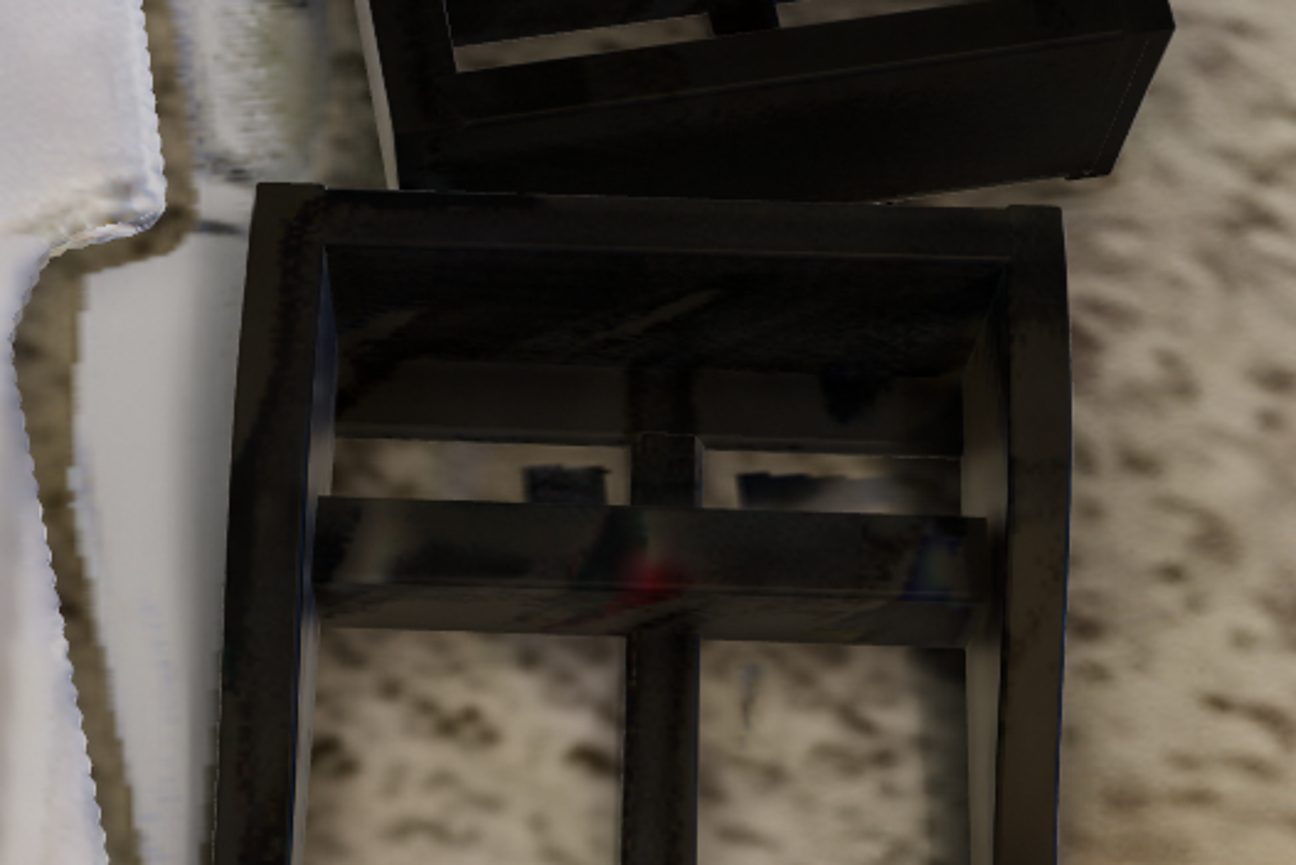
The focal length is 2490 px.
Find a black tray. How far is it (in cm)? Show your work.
Pixel: (392, 343)
Endpoints: (219, 735), (1059, 769)
Span in pixels = √((1059 − 219)² + (769 − 735)²) = 841 px
Actual span ≈ 8.6 cm
Depth = focal length × actual span ÷ span in pixels = 2490 × 8.6 ÷ 841 = 25.5 cm
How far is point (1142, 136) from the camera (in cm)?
29.6
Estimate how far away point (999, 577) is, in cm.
25.6
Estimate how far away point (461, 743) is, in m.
0.272
